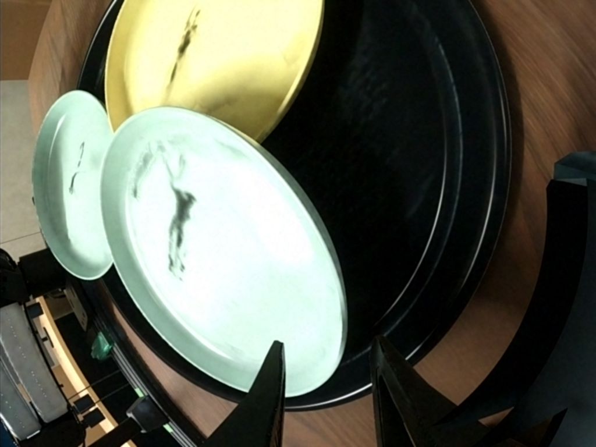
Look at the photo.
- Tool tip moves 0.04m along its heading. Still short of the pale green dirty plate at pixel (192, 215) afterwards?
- Yes.
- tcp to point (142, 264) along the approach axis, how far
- 0.094m.
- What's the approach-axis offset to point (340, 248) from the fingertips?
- 0.046m.
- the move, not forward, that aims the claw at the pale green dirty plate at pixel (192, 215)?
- 0.070m to the left, 0.029m up.
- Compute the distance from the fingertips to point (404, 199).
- 0.071m.
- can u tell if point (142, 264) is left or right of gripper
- Left.
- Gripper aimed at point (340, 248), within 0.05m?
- Yes.
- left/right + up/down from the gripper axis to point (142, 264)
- 0.136m to the left, 0.028m down.
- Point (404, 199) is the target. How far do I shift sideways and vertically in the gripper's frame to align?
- 0.035m to the right, 0.048m up.
